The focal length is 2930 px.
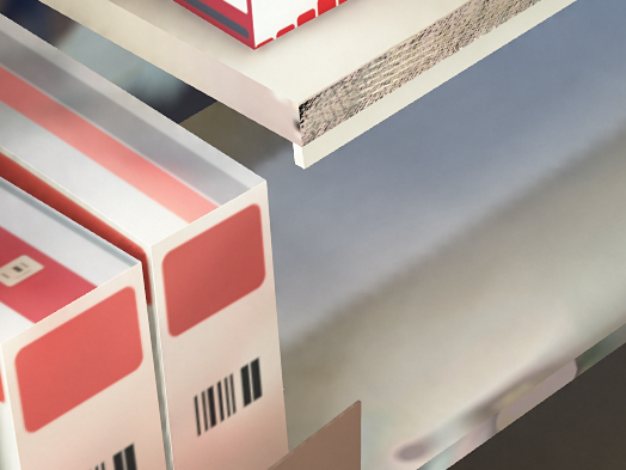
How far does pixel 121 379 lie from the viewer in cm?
162.9

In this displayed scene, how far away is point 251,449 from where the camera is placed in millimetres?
1744

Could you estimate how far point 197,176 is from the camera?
5.423ft

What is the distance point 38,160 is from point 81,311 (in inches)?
4.82

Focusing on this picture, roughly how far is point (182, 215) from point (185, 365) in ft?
0.31

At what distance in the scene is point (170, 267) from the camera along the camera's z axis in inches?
63.81

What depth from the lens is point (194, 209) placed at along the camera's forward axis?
64.08 inches

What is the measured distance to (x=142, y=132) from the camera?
1.69m

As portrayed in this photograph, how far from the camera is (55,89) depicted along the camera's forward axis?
5.653 ft

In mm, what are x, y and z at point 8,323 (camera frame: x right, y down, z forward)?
(-162, 47, 1559)

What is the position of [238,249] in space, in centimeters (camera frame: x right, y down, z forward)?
(-4.2, 0.8, 165.7)

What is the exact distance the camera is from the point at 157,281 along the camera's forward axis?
5.307 ft

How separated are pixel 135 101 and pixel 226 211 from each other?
0.377 ft

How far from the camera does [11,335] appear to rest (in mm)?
1551

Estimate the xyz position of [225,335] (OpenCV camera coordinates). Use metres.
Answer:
(-0.050, 0.058, 1.681)
